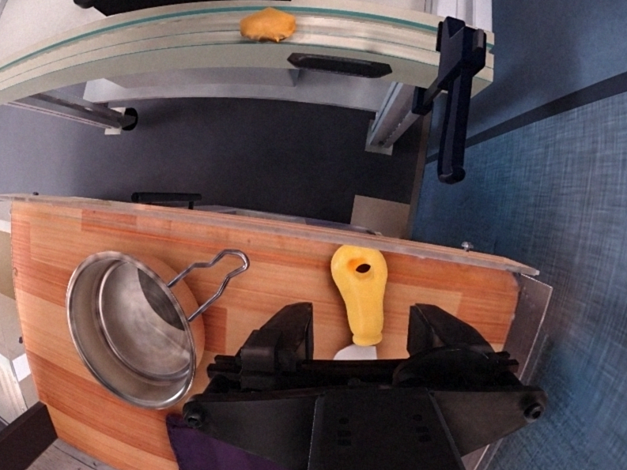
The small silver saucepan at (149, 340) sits 7 inches from the camera.
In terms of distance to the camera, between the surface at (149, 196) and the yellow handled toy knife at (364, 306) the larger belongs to the surface at (149, 196).
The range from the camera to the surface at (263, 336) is 4 inches.
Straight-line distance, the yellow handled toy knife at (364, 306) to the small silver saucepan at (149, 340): 6 inches.
